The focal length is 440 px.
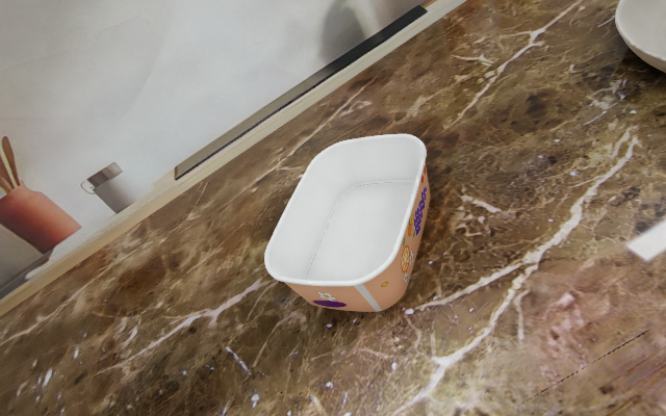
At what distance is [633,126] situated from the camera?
1.221 feet

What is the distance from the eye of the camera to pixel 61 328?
503 millimetres

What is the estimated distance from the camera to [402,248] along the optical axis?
32.8 centimetres

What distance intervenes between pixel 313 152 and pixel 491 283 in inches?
11.42

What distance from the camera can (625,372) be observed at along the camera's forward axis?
25.2cm

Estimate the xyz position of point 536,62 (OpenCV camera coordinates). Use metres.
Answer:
(0.226, -0.161, 0.487)

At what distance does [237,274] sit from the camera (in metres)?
0.446

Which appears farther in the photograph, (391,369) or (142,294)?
(142,294)

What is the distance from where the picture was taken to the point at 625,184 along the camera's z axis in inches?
13.24

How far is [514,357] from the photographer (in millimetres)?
282

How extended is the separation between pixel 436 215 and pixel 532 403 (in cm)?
17.3

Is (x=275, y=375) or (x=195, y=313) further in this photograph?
(x=195, y=313)

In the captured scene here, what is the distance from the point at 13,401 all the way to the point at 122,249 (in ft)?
0.645

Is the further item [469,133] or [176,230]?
[176,230]

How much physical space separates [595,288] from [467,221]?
0.362 ft

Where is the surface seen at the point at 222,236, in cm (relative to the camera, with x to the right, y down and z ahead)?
(-12.7, 3.3, 50.0)

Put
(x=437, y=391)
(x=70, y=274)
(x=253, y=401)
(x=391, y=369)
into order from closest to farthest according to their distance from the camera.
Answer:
1. (x=437, y=391)
2. (x=391, y=369)
3. (x=253, y=401)
4. (x=70, y=274)

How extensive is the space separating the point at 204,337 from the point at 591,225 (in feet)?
1.106

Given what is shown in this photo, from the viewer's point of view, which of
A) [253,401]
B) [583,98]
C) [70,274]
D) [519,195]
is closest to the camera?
[253,401]

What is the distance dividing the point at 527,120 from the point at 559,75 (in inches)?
2.92

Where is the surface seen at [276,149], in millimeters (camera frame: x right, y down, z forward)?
(-76, -79, 587)

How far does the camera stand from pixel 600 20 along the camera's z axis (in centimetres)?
49.3

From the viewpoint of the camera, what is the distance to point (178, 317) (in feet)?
1.431
